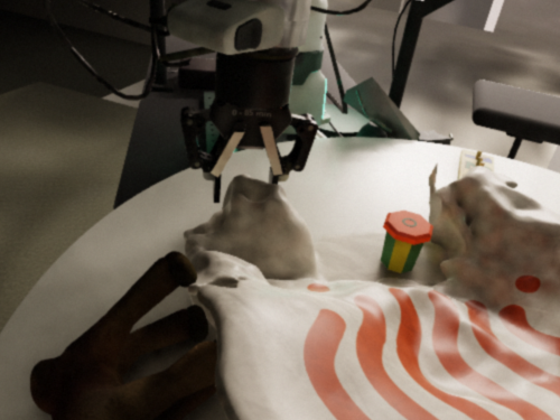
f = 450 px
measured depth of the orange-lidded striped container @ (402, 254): 46.5 centimetres
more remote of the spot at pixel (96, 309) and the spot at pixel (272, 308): The spot at pixel (96, 309)
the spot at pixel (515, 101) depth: 170.8 centimetres
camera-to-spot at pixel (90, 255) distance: 46.2 centimetres
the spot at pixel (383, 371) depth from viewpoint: 30.3 centimetres
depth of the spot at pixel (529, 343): 37.7 centimetres
